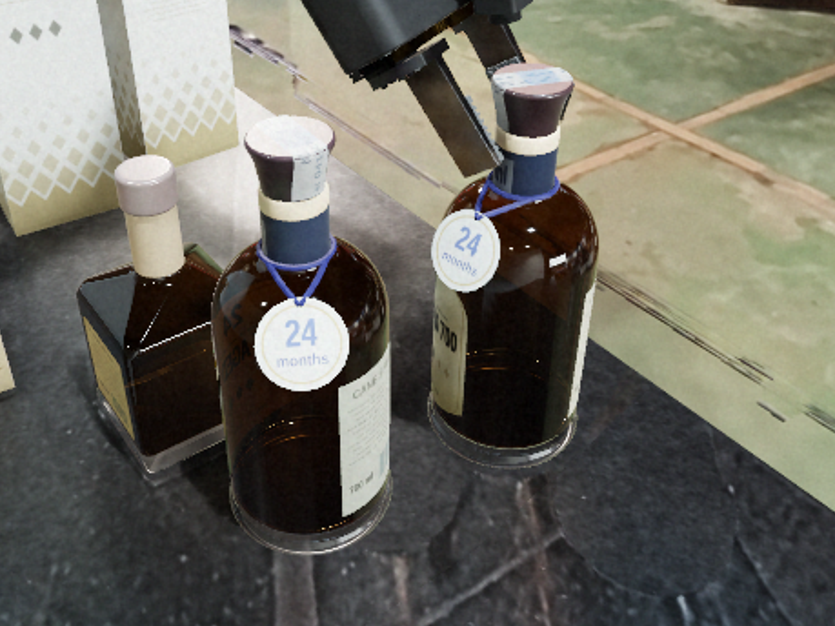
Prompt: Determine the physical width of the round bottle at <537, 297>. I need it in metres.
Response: Approx. 0.090m

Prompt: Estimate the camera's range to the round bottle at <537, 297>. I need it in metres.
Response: Approx. 0.502m

